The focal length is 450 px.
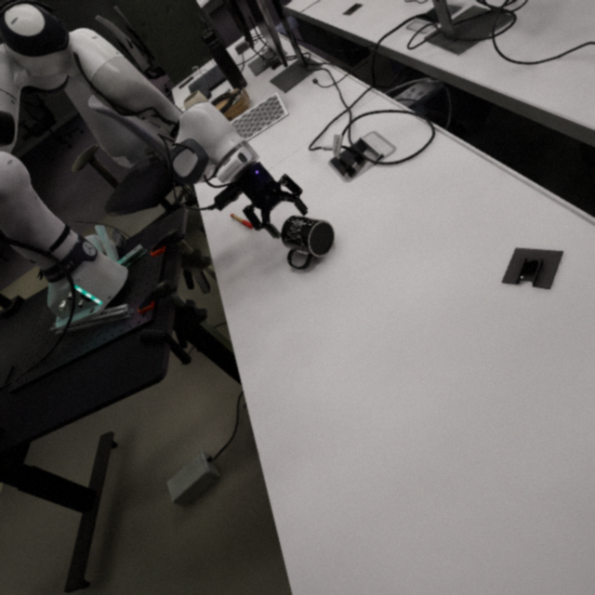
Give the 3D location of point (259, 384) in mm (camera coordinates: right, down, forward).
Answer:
(-74, 171, 877)

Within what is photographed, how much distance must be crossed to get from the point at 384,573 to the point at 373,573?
0.049 feet

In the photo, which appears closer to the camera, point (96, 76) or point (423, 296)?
point (423, 296)

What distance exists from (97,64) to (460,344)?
0.928 meters

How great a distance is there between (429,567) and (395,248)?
575 mm

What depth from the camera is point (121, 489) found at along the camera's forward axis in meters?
1.924

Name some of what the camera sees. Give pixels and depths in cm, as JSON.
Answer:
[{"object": "power outlet hatch lid", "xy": [376, 145], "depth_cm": 120.2}, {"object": "black cylinder", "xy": [222, 53], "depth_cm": 197.3}, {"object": "power pack", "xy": [202, 473], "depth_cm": 166.6}, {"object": "black mug", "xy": [316, 244], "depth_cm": 99.5}]

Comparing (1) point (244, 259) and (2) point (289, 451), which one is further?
(1) point (244, 259)

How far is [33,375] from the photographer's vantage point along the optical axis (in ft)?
3.565

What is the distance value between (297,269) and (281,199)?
0.165m

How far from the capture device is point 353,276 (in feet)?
3.065

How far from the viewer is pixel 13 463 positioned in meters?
1.010

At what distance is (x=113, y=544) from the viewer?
69.32 inches

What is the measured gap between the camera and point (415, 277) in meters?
0.849

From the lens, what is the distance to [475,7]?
140.2cm

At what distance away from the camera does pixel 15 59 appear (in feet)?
3.033

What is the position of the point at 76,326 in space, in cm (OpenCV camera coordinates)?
(-54.8, 7.3, 110.7)

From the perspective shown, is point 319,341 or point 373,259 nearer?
point 319,341
